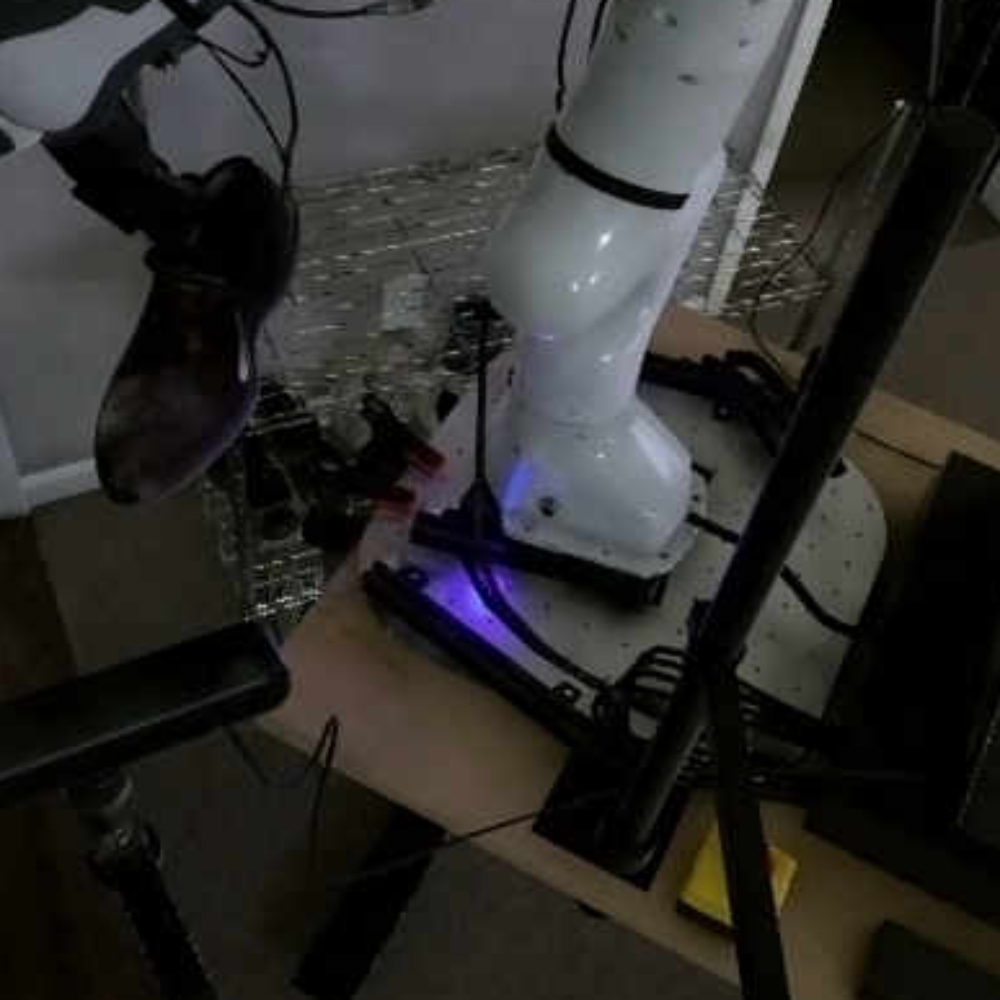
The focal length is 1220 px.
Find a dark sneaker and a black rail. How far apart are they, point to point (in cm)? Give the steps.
Dark sneaker: pixel (205, 404), depth ≈ 102.1 cm
Black rail: pixel (611, 755), depth ≈ 104.4 cm
Difference across the image ≈ 45.5 cm
Depth difference = 104.4 − 102.1 = 2.3 cm
Straight-line distance = √(difference across the image² + depth difference²) = √(45.5² + 2.3²) = 45.6 cm
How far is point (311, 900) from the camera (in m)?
1.708
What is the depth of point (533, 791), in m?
1.048
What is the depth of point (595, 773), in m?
1.062
